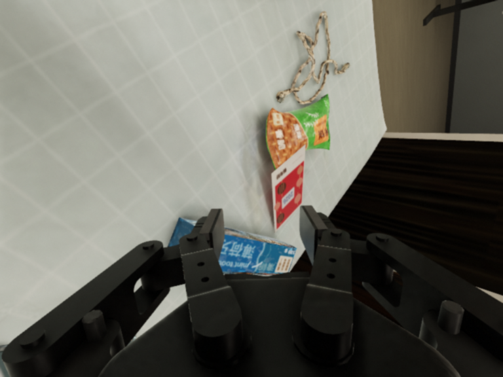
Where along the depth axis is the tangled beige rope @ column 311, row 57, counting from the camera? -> 15.2 in
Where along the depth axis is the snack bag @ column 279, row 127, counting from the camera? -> 14.1 in
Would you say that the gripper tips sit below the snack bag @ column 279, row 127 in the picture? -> yes
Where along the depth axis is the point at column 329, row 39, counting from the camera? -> 17.8 in
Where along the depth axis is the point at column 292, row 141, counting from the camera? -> 14.6 in
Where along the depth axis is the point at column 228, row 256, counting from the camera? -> 12.1 in
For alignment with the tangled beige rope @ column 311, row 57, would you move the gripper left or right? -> right
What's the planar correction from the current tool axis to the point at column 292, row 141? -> 2.1 in right / 1.2 in up
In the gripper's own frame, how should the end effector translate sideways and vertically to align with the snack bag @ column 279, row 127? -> 1.3 in right / 2.0 in up
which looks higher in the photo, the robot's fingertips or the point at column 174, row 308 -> the robot's fingertips
